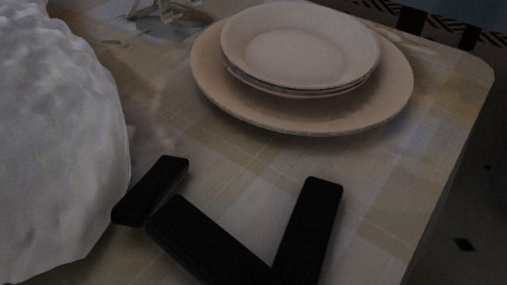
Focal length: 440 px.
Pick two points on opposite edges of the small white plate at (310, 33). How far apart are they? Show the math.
Real size ≈ 13.9 cm
Edge pixels: (221, 45), (377, 45)
Size in the image = 377 - 221 = 156 px
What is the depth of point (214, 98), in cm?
35.4
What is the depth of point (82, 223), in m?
0.254
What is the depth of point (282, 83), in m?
0.353
